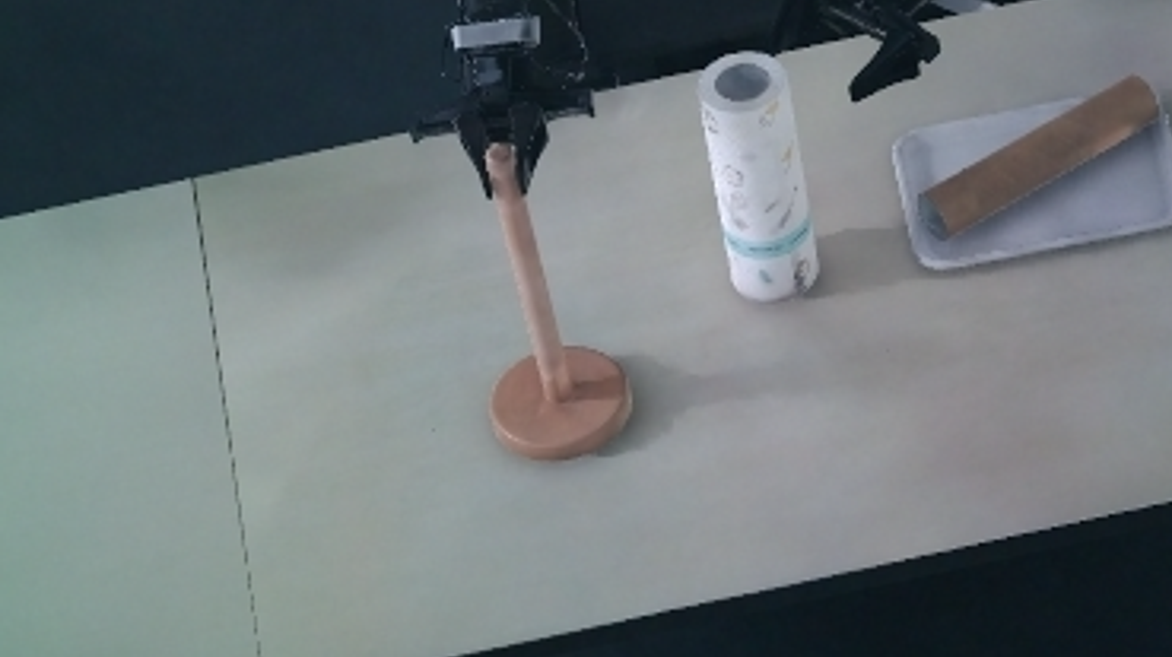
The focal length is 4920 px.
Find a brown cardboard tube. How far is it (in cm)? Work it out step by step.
Position in the image: (1091, 134)
Opposite edges: (924, 222), (1152, 92)
Span in pixels = √((1152 − 924)² + (222 − 92)²) = 262 px
Real span ≈ 24.9 cm
Depth = focal length × real span ÷ span in pixels = 4920 × 24.9 ÷ 262 = 467.6 cm
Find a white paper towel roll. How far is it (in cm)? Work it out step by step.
Position in the image: (744, 134)
Opposite edges: (714, 185), (803, 170)
Span in pixels = √((803 − 714)² + (185 − 170)²) = 90 px
Real span ≈ 8.2 cm
Depth = focal length × real span ÷ span in pixels = 4920 × 8.2 ÷ 90 = 448.3 cm
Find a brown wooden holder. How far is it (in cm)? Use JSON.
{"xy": [554, 388], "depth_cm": 446.7}
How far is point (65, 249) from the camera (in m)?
4.764
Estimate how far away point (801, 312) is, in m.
4.556
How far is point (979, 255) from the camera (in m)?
4.560
